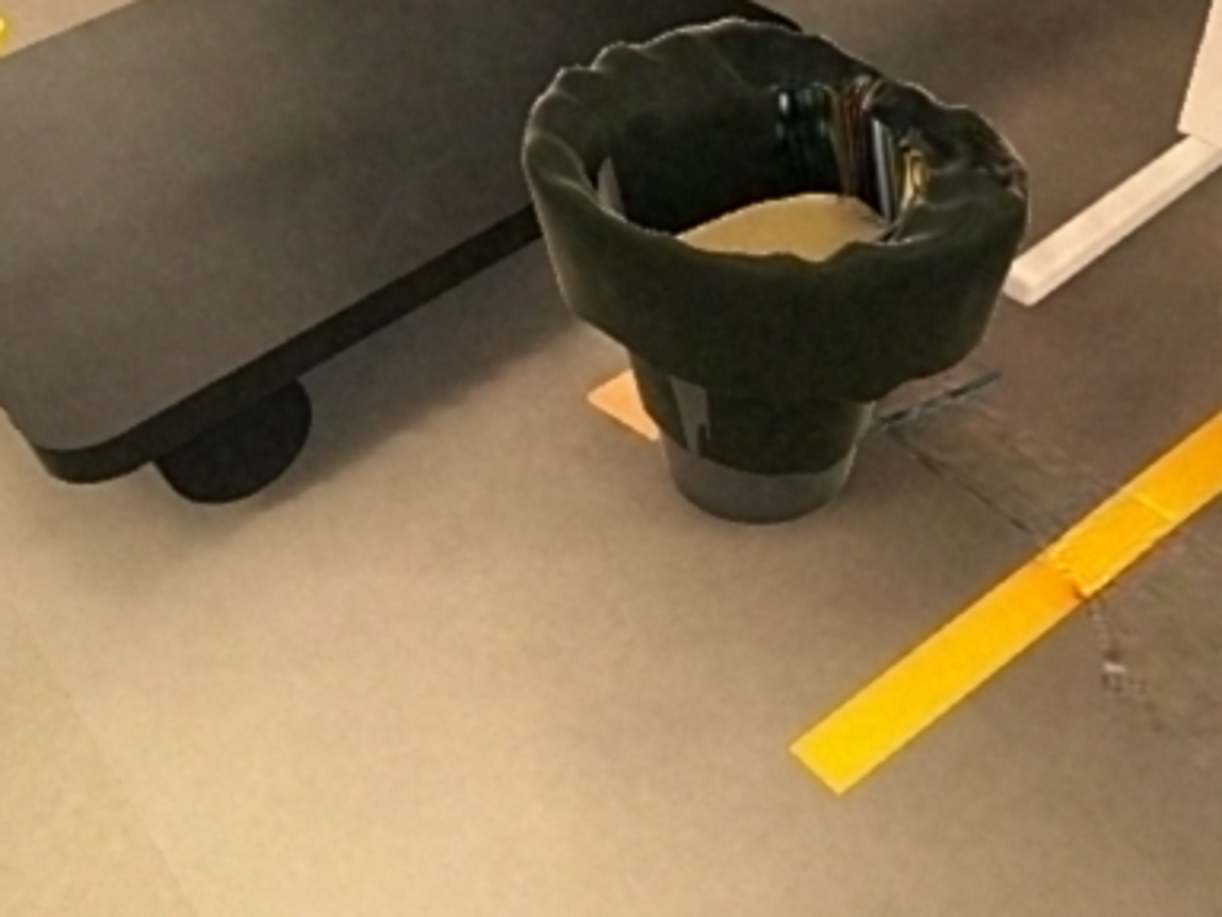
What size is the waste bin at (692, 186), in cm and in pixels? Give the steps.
Real size ≈ 24.9 cm
Edge pixels: (610, 337), (983, 116)
Size in pixels = √((983 - 610)² + (337 - 116)²) = 434 px
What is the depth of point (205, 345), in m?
0.877
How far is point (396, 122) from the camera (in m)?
1.051
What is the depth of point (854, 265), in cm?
65.0
